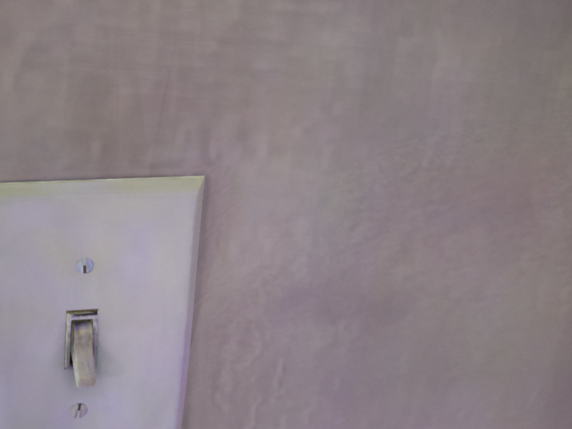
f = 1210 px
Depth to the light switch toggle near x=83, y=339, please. 16.7 in
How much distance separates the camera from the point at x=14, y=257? 15.8 in
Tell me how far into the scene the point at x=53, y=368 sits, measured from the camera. 16.9 in
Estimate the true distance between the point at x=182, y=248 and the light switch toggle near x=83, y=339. 1.9 in
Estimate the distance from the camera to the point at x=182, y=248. 16.5 in
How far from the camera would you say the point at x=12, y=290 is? 16.0 in
